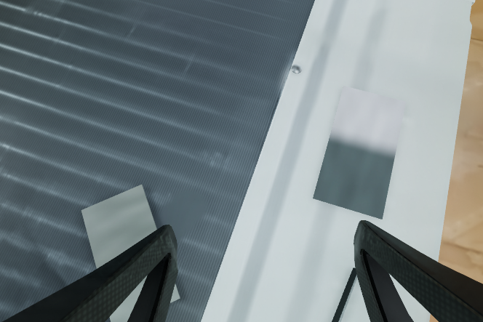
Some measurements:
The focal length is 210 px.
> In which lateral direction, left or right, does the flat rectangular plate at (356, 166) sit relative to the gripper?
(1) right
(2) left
1
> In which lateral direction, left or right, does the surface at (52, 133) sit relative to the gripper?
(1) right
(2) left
2
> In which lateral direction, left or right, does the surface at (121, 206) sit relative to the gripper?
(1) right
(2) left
2
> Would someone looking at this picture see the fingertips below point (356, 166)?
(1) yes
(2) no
1
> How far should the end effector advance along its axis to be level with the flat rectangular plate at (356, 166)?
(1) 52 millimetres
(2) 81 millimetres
2
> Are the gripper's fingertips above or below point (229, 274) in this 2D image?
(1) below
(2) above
2
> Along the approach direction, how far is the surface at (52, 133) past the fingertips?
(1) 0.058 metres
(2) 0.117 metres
2
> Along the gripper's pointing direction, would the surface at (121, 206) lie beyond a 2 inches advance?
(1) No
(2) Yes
2
